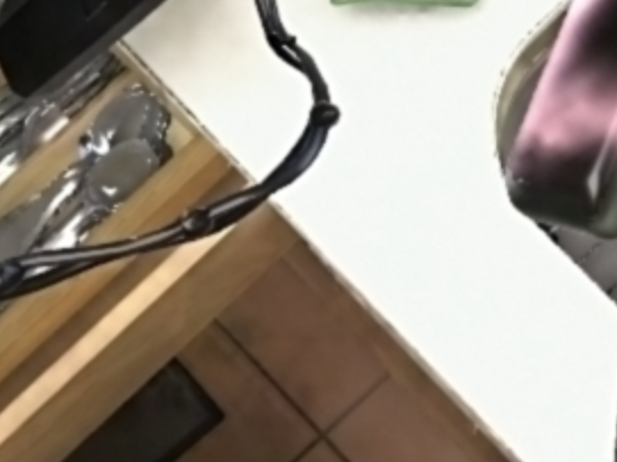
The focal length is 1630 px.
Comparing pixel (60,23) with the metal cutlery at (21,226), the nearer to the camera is pixel (60,23).
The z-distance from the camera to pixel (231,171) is 1075 mm.
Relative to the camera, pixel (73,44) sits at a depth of 709 mm.
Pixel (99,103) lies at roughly 1034 mm from the camera.
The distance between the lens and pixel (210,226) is 544 mm.
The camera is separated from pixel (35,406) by 938 mm.
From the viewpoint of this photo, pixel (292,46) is 617 mm away.
